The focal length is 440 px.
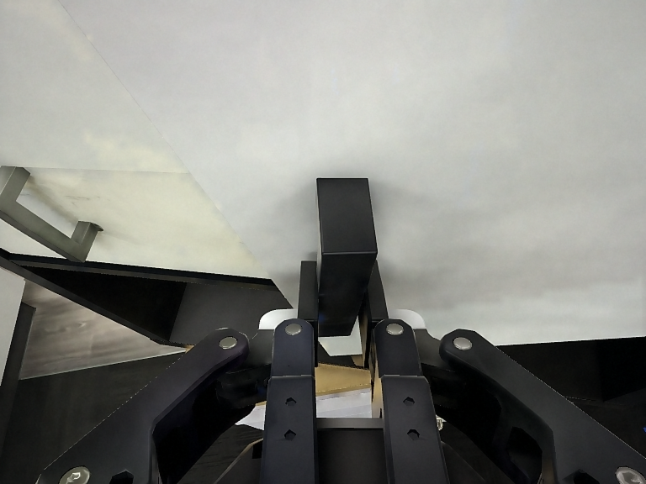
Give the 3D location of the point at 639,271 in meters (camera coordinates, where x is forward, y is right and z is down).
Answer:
(0.213, 0.153, 0.014)

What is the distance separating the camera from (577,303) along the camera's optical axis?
0.833 ft

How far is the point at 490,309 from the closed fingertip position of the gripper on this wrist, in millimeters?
127

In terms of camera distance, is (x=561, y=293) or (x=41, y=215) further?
(x=41, y=215)

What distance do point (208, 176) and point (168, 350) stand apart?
1771mm

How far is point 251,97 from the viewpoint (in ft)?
0.355

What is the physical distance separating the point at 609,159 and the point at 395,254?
0.277ft

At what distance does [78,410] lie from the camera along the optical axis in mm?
1700

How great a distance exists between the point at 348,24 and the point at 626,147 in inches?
3.64

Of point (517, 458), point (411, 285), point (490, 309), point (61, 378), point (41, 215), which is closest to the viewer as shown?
point (517, 458)

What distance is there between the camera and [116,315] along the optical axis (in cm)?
64.4

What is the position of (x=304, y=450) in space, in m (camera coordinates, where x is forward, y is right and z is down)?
(0.093, -0.004, 0.044)

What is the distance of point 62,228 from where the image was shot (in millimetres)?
376

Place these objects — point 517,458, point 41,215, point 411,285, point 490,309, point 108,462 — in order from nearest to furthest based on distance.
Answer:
point 108,462 < point 517,458 < point 411,285 < point 490,309 < point 41,215

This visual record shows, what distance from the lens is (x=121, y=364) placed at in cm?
176.0

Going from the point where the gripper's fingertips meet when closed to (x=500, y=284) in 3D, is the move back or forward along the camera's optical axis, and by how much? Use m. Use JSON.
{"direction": "forward", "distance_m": 0.047}

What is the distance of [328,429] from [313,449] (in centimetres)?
1.3

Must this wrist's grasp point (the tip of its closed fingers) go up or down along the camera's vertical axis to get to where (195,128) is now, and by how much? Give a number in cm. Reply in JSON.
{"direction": "up", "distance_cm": 4.6}

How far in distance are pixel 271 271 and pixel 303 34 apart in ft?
0.415

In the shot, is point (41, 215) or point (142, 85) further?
point (41, 215)

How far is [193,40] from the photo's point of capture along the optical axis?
94mm

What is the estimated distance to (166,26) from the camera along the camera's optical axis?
90 mm

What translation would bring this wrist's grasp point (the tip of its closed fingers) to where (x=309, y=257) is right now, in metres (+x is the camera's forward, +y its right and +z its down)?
(0.014, -0.012, -0.009)

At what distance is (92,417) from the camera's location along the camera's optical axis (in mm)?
1677

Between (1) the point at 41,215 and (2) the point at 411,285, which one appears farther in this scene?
(1) the point at 41,215

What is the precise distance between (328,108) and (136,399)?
8.7cm

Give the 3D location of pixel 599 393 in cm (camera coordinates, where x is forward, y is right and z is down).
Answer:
(62.3, 38.9, 21.4)
